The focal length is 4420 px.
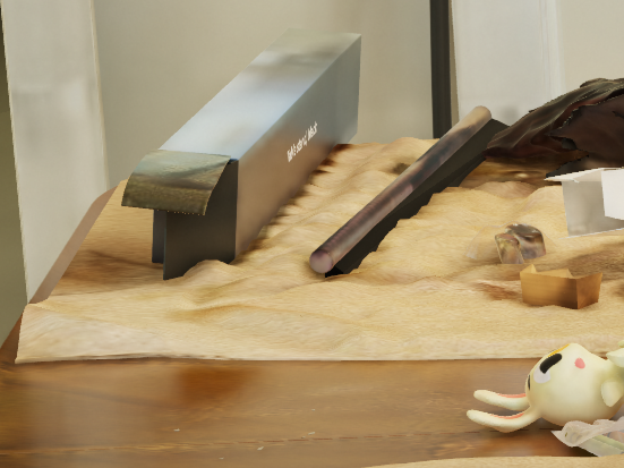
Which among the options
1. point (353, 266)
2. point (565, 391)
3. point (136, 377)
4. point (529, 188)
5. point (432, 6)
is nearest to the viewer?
point (565, 391)

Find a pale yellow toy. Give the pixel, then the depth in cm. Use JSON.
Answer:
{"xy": [578, 376], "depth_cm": 262.4}

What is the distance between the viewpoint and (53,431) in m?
2.72

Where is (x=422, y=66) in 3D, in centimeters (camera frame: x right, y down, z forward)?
(11.2, -17.0, 446.7)

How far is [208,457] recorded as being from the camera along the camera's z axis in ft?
8.67

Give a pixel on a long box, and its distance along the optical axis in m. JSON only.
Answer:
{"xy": [197, 220], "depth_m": 3.030}

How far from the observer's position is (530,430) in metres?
2.64

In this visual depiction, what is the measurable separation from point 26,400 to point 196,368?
0.12 m

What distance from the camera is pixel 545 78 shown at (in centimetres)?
444.4

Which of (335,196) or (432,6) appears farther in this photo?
(432,6)

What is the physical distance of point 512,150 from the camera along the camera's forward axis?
129.17 inches

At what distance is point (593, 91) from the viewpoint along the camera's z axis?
3286mm

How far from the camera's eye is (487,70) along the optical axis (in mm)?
4440

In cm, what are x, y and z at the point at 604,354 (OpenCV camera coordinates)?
(18.4, 7.6, 278.5)

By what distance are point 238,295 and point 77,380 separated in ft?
0.60

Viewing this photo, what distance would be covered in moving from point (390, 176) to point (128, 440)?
60.8cm

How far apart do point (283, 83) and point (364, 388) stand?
559 mm

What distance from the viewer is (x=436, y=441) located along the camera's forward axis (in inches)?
103.80

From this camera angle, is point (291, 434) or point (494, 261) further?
point (494, 261)

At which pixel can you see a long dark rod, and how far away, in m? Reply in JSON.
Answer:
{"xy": [428, 181], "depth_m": 3.206}
